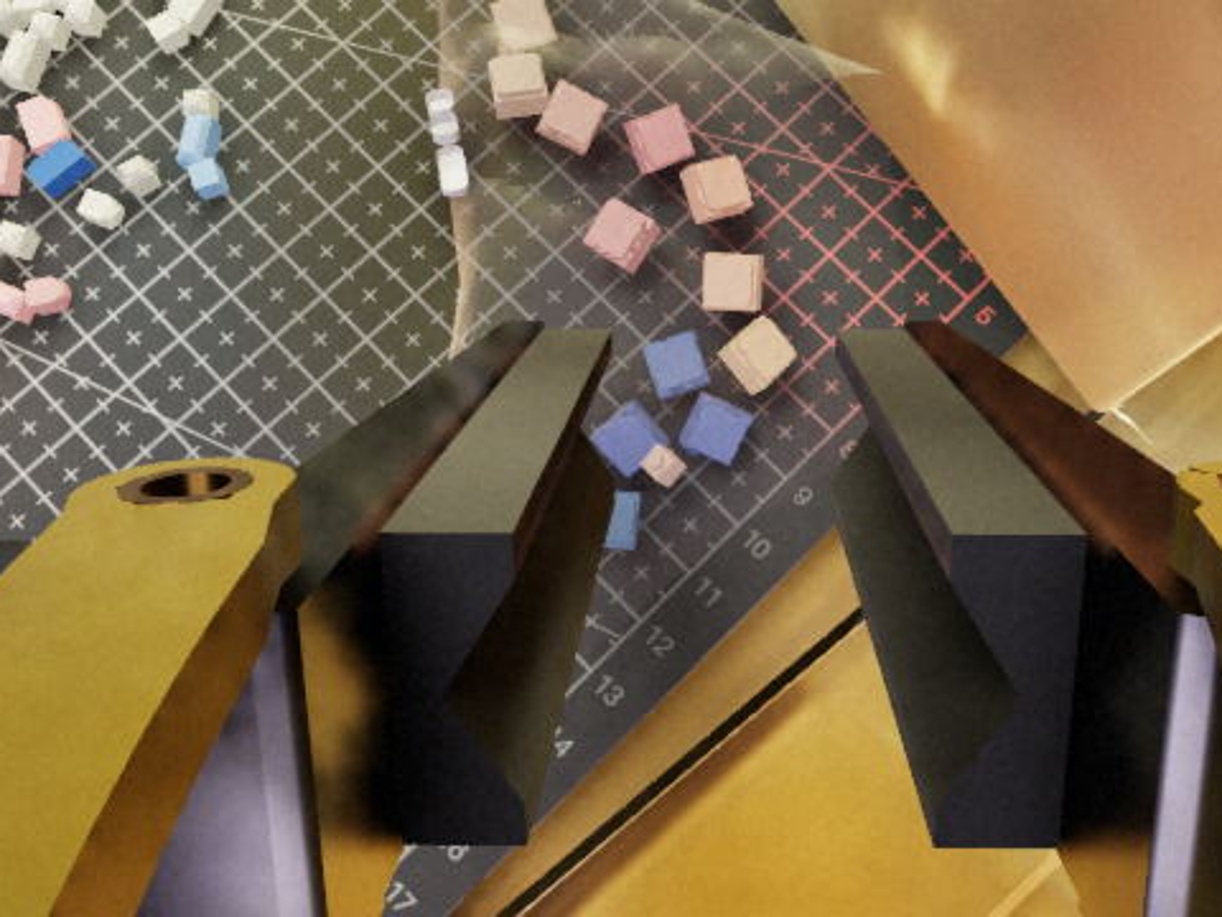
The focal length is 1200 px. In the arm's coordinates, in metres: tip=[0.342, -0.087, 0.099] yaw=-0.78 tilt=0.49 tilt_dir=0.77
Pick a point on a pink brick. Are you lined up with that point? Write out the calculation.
Pink brick: pixel (39, 128)
Spot straight below the gripper: (718, 480)
Gap right in the image ≈ -0.104 m
Gap up in the image ≈ 0.056 m
Image right, in the arm's axes = (cos(yaw), sin(yaw)) = (cos(-0.78), sin(-0.78)) = (0.711, -0.703)
Image up, in the arm's axes = (-sin(yaw), cos(yaw)) = (0.703, 0.711)
Move = gap right × image right + gap up × image up = -0.104 × (0.711, -0.703) + 0.056 × (0.703, 0.711) = (-0.035, 0.113) m
Goal = tip + move = (0.342, -0.087) + (-0.035, 0.113) = (0.307, 0.026) m
Distance to move = √((-0.035)² + 0.113²) = 0.118 m
Lined up (within 0.02 m)? 0.118 ≥ 0.02, so no
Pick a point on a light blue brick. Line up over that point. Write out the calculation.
Light blue brick: pixel (204, 146)
Spot straight below the gripper: (718, 480)
Gap right in the image ≈ -0.078 m
Gap up in the image ≈ 0.053 m
Image right, in the arm's axes = (cos(yaw), sin(yaw)) = (cos(-0.78), sin(-0.78)) = (0.711, -0.703)
Image up, in the arm's axes = (-sin(yaw), cos(yaw)) = (0.703, 0.711)
Move = gap right × image right + gap up × image up = -0.078 × (0.711, -0.703) + 0.053 × (0.703, 0.711) = (-0.018, 0.093) m
Goal = tip + move = (0.342, -0.087) + (-0.018, 0.093) = (0.324, 0.006) m
Distance to move = √((-0.018)² + 0.093²) = 0.095 m
Lined up already (within 0.02 m)? 0.095 ≥ 0.02, so no
